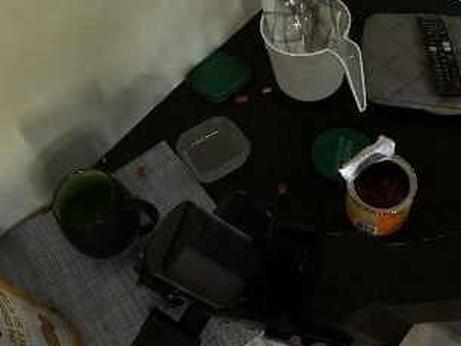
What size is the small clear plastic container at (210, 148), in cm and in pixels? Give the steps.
Physical span ≈ 9.2 cm
Edge pixels: (184, 166), (241, 131)
Apparent span = √((241 − 184)² + (166 − 131)²) = 67 px
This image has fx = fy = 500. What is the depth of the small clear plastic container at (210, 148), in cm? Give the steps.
Distance = focal length × physical span ÷ apparent span = 500 × 9.2 ÷ 67 = 68.7 cm
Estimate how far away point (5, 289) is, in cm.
54.8
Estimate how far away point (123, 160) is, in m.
0.753
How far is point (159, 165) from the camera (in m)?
0.728
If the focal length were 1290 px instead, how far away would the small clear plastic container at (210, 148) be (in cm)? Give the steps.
Distance = focal length × physical span ÷ apparent span = 1290 × 9.2 ÷ 67 = 177.1 cm
